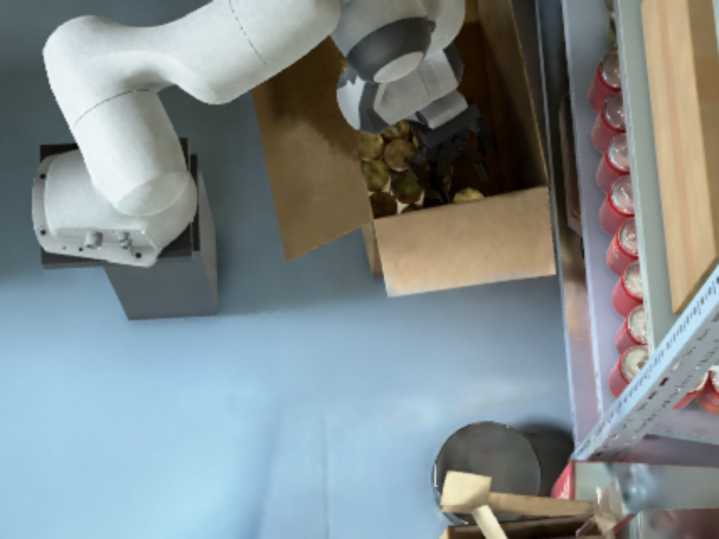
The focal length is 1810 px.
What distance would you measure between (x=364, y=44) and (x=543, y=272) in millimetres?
644

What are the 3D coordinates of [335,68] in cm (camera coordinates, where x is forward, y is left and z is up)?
(268.1, 3.5, 29.8)

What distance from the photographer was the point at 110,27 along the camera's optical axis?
2140 millimetres

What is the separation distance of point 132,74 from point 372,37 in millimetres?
284

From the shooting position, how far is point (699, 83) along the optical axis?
1.86 m

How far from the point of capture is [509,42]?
274.1cm

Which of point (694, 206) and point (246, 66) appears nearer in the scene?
point (694, 206)

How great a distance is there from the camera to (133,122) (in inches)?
82.74

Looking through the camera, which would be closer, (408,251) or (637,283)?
(637,283)

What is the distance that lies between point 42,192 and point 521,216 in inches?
26.97

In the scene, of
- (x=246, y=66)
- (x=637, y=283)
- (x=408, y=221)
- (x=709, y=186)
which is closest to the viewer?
(x=709, y=186)

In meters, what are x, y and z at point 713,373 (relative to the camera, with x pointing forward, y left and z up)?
(2.325, -0.454, -0.133)

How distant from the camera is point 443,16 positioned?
2.23 m

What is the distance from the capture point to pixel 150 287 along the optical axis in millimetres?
2653

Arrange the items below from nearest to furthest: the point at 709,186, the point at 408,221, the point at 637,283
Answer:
the point at 709,186 → the point at 637,283 → the point at 408,221

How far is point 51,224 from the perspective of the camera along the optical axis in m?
2.42

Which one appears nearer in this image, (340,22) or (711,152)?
(711,152)

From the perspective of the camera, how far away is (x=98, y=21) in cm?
214.9

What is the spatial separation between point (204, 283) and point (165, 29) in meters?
0.62

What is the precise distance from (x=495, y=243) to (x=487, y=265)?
3.4 cm

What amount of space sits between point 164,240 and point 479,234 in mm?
477

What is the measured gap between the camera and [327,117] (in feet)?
8.78

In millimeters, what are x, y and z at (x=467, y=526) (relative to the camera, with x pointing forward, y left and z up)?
(2414, -144, -342)
